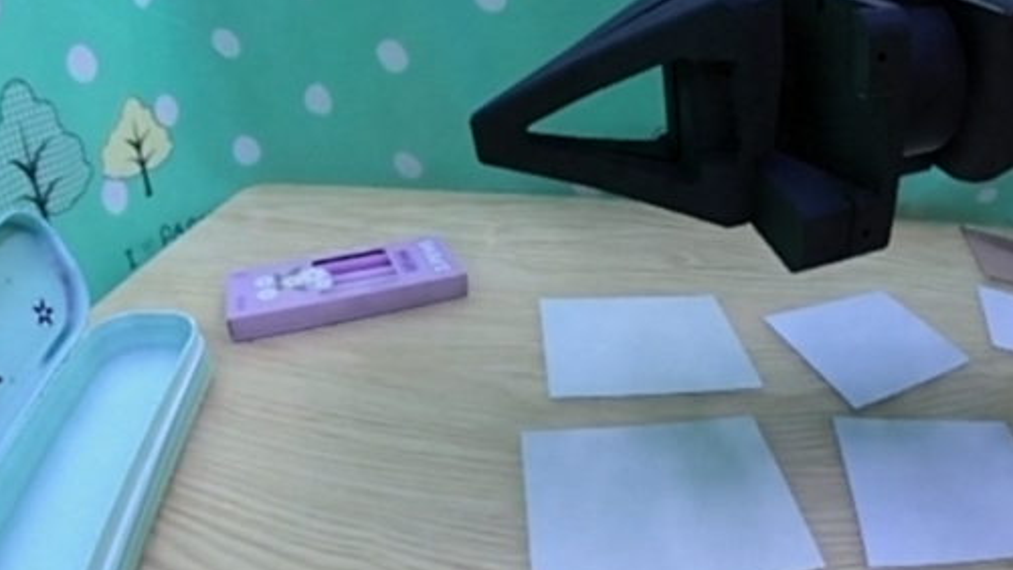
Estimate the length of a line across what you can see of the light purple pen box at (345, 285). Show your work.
True size ≈ 14.1 cm
Edges: (226, 308), (460, 264)
Apparent size = √((460 − 226)² + (308 − 264)²) = 238 px
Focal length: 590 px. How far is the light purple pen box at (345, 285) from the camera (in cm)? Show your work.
Depth = focal length × true size / apparent size = 590 × 14.1 / 238 = 35.0 cm
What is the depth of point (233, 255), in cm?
40.5
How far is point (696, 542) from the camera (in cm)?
19.1
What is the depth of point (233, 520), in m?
0.199
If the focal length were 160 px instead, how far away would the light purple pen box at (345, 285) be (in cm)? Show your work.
Depth = focal length × true size / apparent size = 160 × 14.1 / 238 = 9.5 cm
